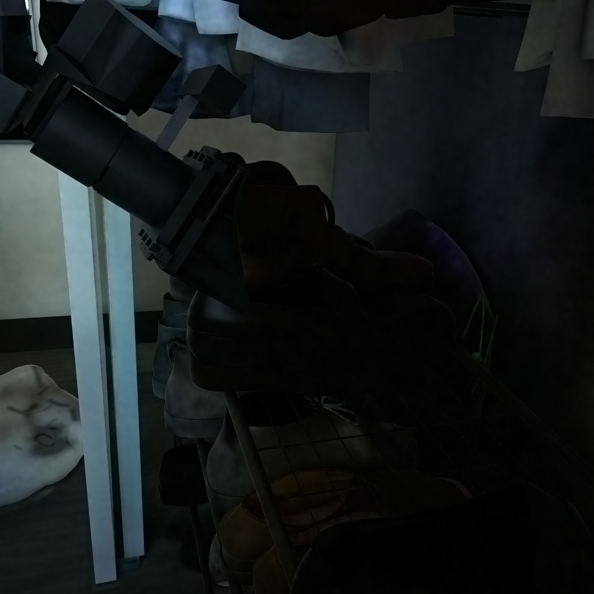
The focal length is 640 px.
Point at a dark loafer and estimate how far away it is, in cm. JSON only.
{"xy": [295, 328], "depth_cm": 63.1}
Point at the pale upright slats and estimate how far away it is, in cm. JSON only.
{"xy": [120, 328], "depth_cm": 91.5}
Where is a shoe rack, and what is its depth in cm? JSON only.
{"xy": [277, 518], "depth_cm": 47.7}
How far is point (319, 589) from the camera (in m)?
0.32
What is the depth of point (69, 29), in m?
0.43
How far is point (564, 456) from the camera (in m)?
0.57
